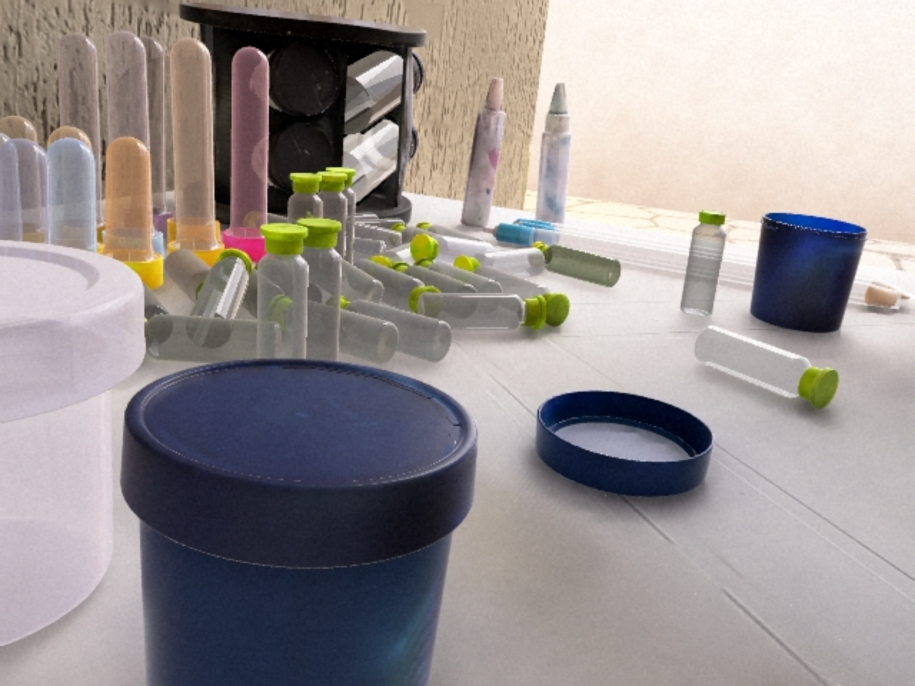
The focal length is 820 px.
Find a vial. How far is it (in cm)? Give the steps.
Pixel: (511, 310)
Endpoints: (478, 293), (478, 331)
Size in the image = 331 − 293 = 38 px
Actual size ≈ 1.9 cm
Depth = focal length × actual size / size in the image = 820 × 1.9 / 38 = 41.0 cm
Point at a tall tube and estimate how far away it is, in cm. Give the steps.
Pixel: (242, 143)
Endpoints: (245, 237), (253, 47)
Size in the image = √((253 − 245)² + (237 − 47)²) = 190 px
Actual size ≈ 11.1 cm
Depth = focal length × actual size / size in the image = 820 × 11.1 / 190 = 47.9 cm
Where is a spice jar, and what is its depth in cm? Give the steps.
Pixel: (312, 76)
Endpoints: (300, 40), (304, 114)
Size in the image = √((304 − 300)² + (114 − 40)²) = 74 px
Actual size ≈ 4.8 cm
Depth = focal length × actual size / size in the image = 820 × 4.8 / 74 = 53.2 cm
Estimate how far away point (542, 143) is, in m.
0.681
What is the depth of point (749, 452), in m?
0.300
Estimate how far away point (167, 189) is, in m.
0.773
